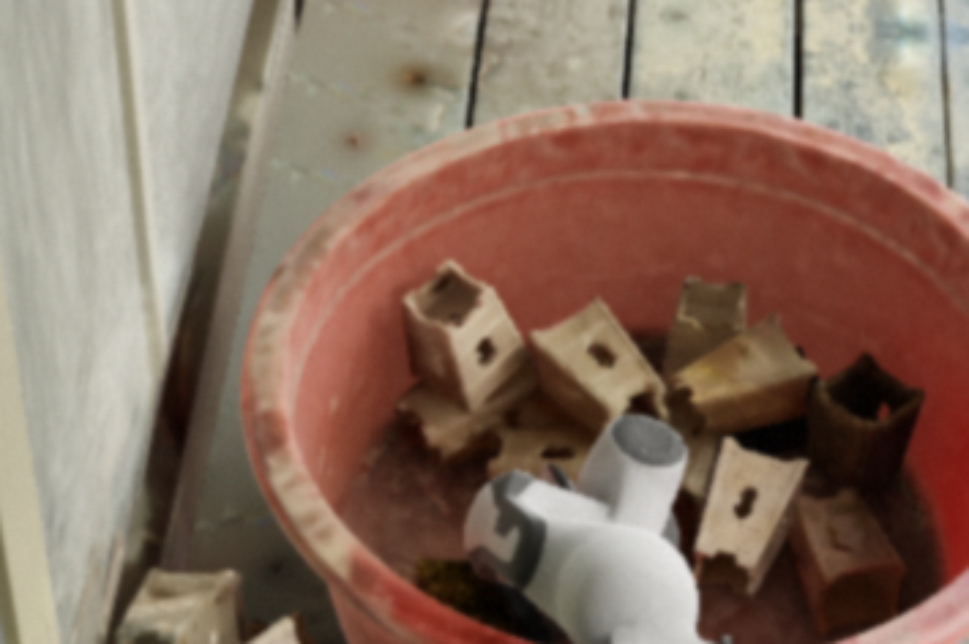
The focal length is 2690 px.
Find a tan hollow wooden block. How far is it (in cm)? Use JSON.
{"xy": [743, 560], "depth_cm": 261.4}
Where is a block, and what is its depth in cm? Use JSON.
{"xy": [465, 440], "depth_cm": 276.1}
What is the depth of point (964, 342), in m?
2.63
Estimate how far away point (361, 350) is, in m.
2.71
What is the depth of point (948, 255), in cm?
262.4
